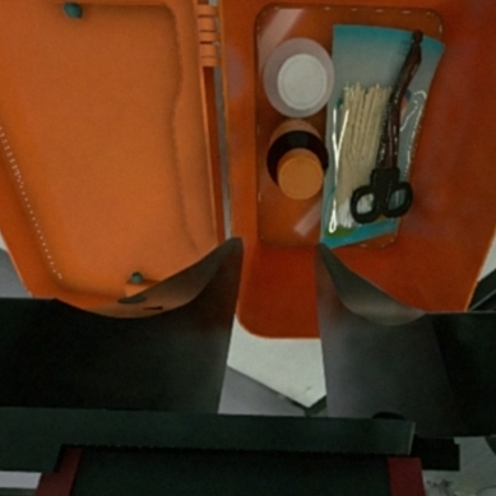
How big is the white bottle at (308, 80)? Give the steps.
Physical size ≈ 2.7 cm
Edge pixels: (277, 80), (327, 80)
Apparent size = 327 − 277 = 50 px
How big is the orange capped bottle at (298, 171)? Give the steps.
Physical size ≈ 3.1 cm
Edge pixels: (294, 149), (304, 198)
Apparent size = √((304 − 294)² + (198 − 149)²) = 50 px
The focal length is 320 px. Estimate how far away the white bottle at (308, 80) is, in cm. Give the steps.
Depth = focal length × physical size ÷ apparent size = 320 × 2.7 ÷ 50 = 17.3 cm
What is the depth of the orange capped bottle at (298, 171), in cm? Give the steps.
Depth = focal length × physical size ÷ apparent size = 320 × 3.1 ÷ 50 = 19.8 cm
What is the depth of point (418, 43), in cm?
23.2
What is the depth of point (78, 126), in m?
0.198
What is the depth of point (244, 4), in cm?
18.2
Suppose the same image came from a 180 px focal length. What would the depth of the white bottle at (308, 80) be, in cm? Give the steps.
Depth = focal length × physical size ÷ apparent size = 180 × 2.7 ÷ 50 = 9.7 cm
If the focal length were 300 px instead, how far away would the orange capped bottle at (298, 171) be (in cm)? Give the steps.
Depth = focal length × physical size ÷ apparent size = 300 × 3.1 ÷ 50 = 18.6 cm
